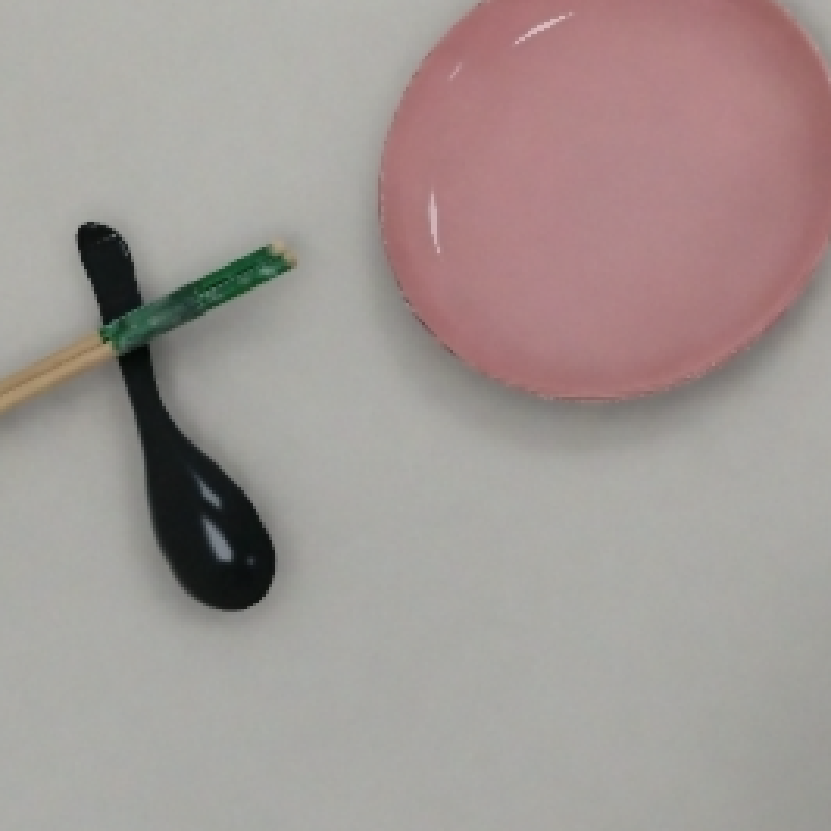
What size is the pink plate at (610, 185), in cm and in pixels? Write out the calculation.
Real span ≈ 17.1 cm
Edge pixels: (443, 344), (782, 6)
Span in the image = √((782 − 443)² + (344 − 6)²) = 479 px
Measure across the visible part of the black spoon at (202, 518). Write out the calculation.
Real span ≈ 10.6 cm
Edge pixels: (121, 356), (247, 608)
Span in the image = √((247 − 121)² + (608 − 356)²) = 282 px
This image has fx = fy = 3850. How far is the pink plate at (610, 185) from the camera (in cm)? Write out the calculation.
Distance from the camera = focal length × real span / span in the image = 3850 × 17.1 / 479 = 137.4 cm
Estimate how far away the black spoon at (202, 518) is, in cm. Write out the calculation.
Distance from the camera = focal length × real span / span in the image = 3850 × 10.6 / 282 = 144.7 cm
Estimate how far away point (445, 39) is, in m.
1.403
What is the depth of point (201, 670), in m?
1.385
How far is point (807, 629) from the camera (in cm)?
132.3
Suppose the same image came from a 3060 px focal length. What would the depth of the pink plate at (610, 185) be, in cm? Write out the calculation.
Distance from the camera = focal length × real span / span in the image = 3060 × 17.1 / 479 = 109.2 cm
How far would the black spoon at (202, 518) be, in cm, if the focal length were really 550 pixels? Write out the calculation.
Distance from the camera = focal length × real span / span in the image = 550 × 10.6 / 282 = 20.7 cm
